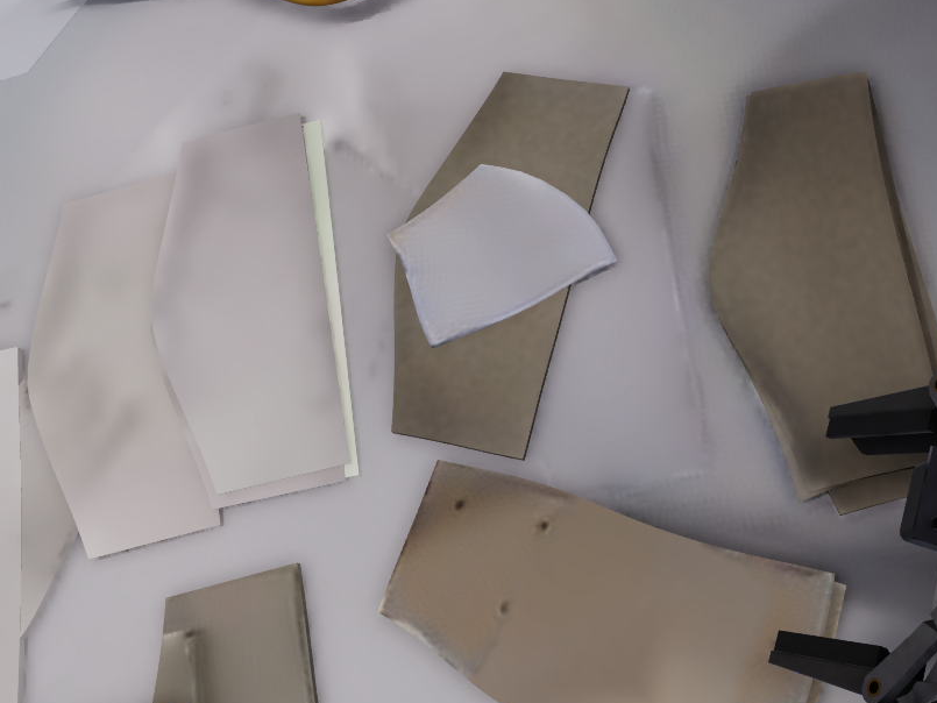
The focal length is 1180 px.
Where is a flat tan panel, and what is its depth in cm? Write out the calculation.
Location: (490, 552)
Opposite edges: (398, 559), (811, 686)
Span in the image = √((811 - 398)² + (686 - 559)²) = 432 px
Physical span ≈ 19.1 cm
Depth = focal length × physical span / span in the image = 1180 × 19.1 / 432 = 52.2 cm
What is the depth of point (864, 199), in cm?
55.6
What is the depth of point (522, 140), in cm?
60.4
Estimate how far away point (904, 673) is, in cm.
36.6
